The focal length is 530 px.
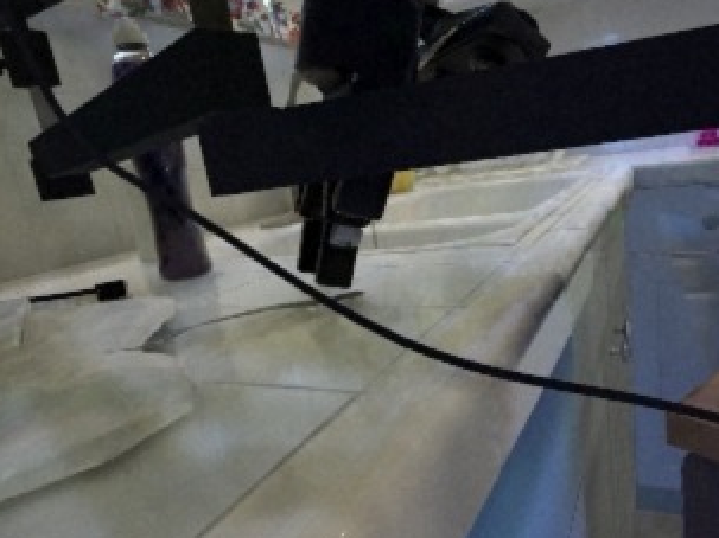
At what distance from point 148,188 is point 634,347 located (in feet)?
3.999

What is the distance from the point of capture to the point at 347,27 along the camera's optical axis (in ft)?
0.989

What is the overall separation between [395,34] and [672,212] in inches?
39.76

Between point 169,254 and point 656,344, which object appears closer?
point 169,254

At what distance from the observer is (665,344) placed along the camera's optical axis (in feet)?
3.780

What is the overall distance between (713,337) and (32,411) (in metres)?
1.262

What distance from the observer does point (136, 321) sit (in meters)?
0.351

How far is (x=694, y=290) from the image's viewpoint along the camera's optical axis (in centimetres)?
109.4

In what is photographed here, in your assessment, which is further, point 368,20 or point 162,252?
point 162,252

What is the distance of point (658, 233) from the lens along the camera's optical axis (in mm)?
1100

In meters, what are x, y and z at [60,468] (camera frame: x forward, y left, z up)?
(0.187, 0.099, -0.067)

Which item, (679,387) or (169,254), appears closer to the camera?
(169,254)

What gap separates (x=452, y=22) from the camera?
1.066 feet

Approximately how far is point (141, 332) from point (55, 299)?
0.888 feet

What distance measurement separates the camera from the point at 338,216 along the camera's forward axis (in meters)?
0.304

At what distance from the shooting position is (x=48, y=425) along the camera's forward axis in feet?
0.715

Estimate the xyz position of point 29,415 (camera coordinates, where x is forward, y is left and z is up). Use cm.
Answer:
(23.0, 13.3, -6.0)
